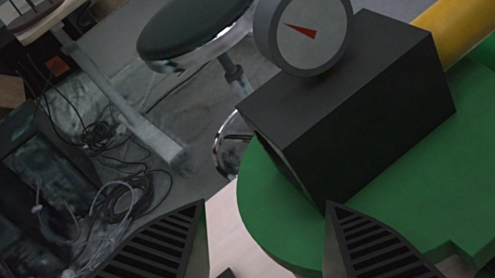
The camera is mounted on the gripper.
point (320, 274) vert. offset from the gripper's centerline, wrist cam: Down: 3.3 cm.
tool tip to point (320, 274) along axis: 2.2 cm.
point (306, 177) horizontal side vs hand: Right.
